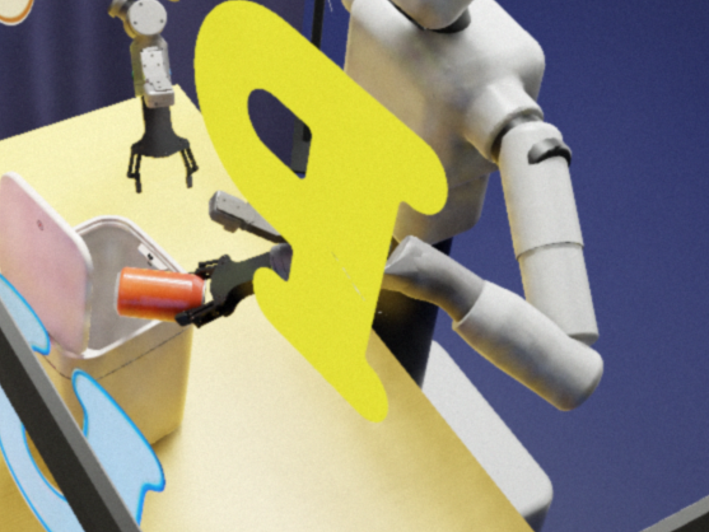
Input: which one closer to camera, the red pop can at <148, 288> or the point at <88, 50>?
Output: the red pop can at <148, 288>
Input: Is the point at <229, 185> farther from the camera than the point at <311, 497>, or is it the other way around?
Output: the point at <229, 185>
Input: Depth-wise, the point at <204, 185> or the point at <610, 480>: which comes first?
Output: the point at <204, 185>
Input: does the point at <614, 421> sit further than 5.3 m away from the lens
Output: no
Input: How far apart, point to point, are the red pop can at <148, 288> and the point at <204, 185>? No need to be exact.
Output: 0.7 m
Input: Depth reading at the point at <382, 508>? No need to be exact.
Output: 2.2 m
Input: dist the point at <382, 508> to the point at <311, 497>? No need to be exact.
Output: 0.1 m
